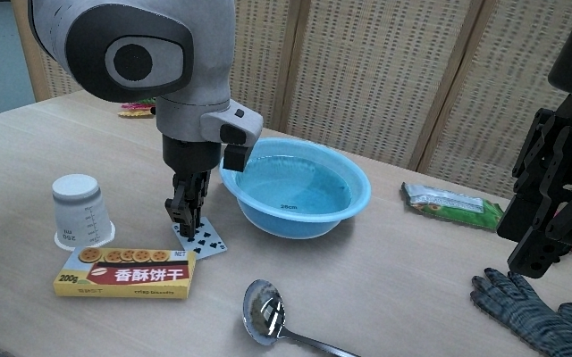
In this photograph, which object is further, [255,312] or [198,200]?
[198,200]

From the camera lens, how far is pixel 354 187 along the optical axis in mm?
603

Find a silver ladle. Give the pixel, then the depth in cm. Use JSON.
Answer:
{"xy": [260, 324], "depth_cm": 40.9}

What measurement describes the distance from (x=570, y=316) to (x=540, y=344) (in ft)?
0.317

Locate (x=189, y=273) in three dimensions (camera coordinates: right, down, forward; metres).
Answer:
(-0.123, 0.122, 0.435)

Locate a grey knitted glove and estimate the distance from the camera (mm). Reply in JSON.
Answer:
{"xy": [528, 321], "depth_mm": 473}

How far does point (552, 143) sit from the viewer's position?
0.238m

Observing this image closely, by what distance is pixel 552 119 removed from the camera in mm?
234

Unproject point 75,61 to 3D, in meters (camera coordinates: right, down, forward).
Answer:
(-0.177, -0.099, 0.286)

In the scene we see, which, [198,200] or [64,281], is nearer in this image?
[64,281]

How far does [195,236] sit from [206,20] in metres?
0.314

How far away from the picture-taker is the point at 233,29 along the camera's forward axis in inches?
14.60

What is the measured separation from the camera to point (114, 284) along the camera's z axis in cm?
40.4

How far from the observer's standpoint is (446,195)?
0.705 metres

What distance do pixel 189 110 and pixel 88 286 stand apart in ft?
0.787

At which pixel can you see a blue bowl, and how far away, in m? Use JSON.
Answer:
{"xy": [316, 194], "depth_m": 0.587}

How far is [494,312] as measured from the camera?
48.0cm

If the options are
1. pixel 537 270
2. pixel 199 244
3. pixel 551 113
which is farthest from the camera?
pixel 199 244

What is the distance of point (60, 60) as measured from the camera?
1.000ft

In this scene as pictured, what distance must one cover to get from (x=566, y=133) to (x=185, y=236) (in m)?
0.460
